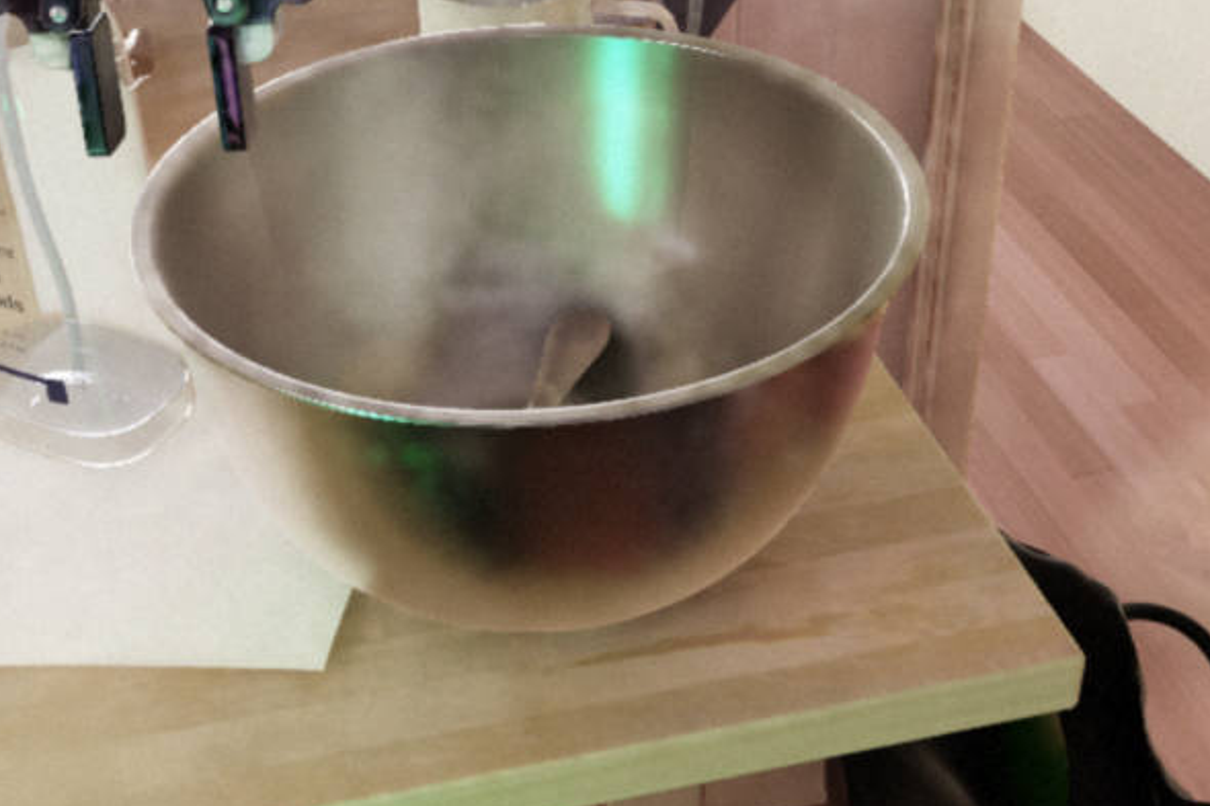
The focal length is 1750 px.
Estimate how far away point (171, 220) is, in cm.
59.4
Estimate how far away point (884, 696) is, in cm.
55.8
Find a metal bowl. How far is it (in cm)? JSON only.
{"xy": [468, 228], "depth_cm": 70.6}
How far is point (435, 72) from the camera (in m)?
0.679
